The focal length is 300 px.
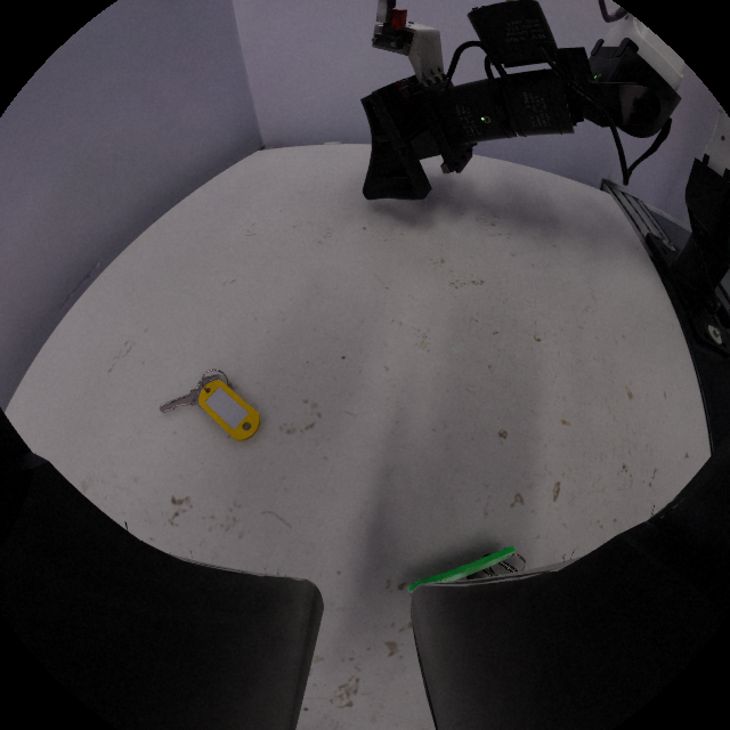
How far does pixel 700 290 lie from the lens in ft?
0.579

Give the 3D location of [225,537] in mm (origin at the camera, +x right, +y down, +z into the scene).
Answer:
(-73, 91, 130)

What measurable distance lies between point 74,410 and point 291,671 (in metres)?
0.286

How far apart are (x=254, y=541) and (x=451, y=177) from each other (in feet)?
1.431

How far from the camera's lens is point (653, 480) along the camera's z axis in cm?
11.9

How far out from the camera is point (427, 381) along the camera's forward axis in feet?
0.571

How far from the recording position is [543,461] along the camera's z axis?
14.0 cm

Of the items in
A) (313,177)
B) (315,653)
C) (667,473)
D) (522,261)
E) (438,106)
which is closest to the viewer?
(315,653)

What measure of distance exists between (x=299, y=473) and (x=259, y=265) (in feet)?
0.624

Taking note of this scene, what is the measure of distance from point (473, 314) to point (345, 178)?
0.283 metres

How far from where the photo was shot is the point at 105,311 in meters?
0.251

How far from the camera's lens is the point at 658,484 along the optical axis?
116mm

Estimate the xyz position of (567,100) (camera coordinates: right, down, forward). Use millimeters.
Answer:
(145, -189, 123)

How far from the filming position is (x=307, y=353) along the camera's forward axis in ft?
0.631

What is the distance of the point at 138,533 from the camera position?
0.128 metres

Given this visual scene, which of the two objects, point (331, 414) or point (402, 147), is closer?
point (331, 414)

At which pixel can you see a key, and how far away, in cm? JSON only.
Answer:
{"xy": [219, 404], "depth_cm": 17.0}

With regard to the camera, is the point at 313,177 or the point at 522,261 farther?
the point at 313,177
